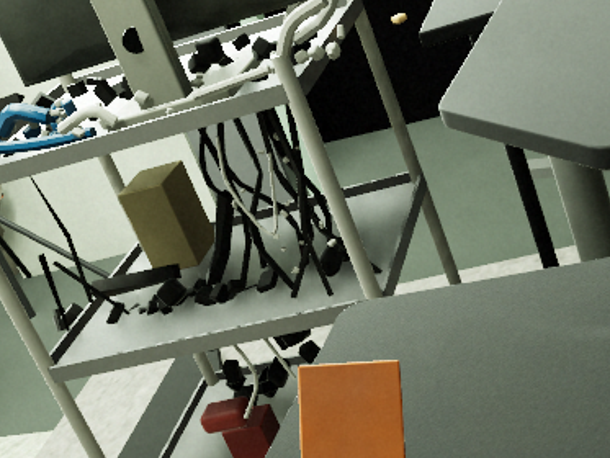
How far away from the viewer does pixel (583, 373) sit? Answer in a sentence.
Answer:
It's about 72.5 cm away.
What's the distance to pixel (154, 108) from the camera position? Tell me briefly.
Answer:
Approximately 139.8 cm.
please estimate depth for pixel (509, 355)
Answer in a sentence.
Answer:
The camera is 77.9 cm from pixel (509, 355).
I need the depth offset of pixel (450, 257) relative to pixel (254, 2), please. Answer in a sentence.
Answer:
It's 46.4 cm farther away.
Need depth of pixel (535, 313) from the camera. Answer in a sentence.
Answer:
I'd estimate 81.8 cm.
